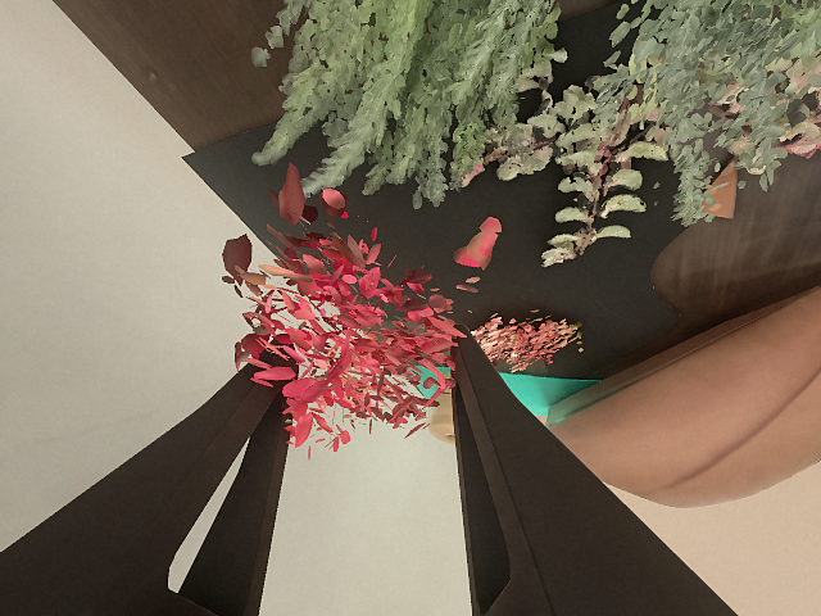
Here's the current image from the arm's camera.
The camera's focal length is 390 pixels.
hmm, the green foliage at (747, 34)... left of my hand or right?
Should be right.
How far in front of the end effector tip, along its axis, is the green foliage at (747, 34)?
Roughly 33 mm ahead of the tips.
